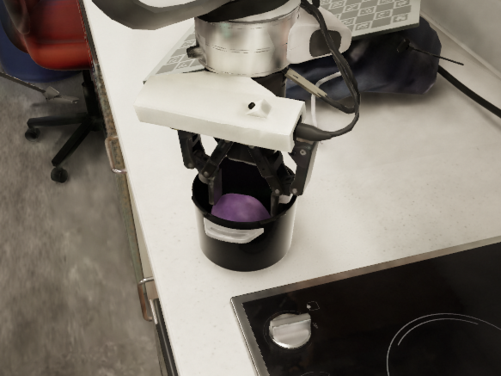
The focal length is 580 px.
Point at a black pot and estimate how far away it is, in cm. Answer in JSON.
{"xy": [215, 237], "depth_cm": 57.5}
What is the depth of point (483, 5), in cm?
94.1
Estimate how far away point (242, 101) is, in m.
0.449
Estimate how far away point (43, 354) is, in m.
1.611
